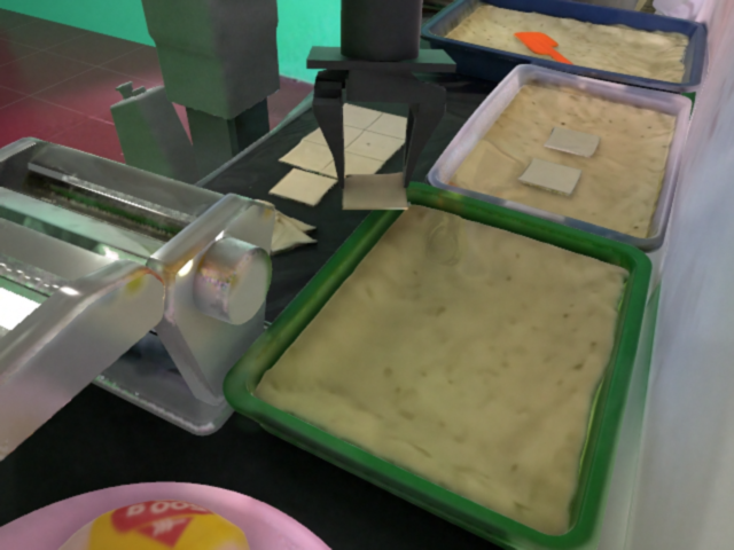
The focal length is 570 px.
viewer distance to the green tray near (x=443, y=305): 42.7 cm
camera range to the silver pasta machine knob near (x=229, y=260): 29.7 cm
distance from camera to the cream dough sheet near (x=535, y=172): 57.3 cm
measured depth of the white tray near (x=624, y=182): 56.9 cm
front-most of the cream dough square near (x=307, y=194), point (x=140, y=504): point (x=140, y=504)
